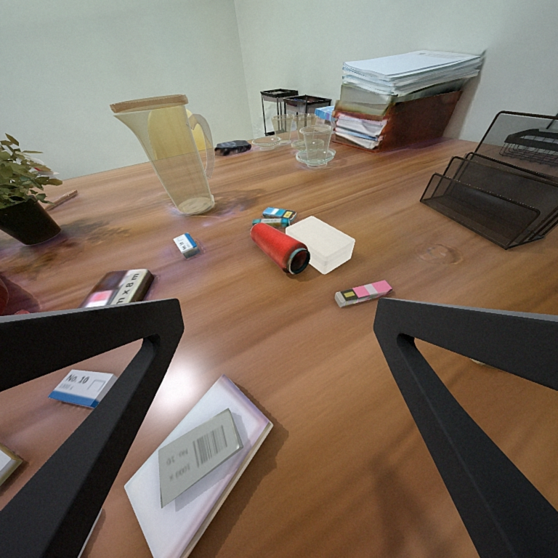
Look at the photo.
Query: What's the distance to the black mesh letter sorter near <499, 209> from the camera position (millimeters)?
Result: It's roughly 293 mm from the lens.
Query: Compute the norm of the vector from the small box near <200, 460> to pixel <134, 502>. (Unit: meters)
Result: approx 0.052 m
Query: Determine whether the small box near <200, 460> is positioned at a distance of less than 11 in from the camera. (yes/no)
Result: yes
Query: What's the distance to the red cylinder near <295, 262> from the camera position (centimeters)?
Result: Roughly 28.6 cm.
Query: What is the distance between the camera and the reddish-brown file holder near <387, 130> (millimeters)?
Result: 618 mm.
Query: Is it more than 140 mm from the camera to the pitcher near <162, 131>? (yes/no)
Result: yes
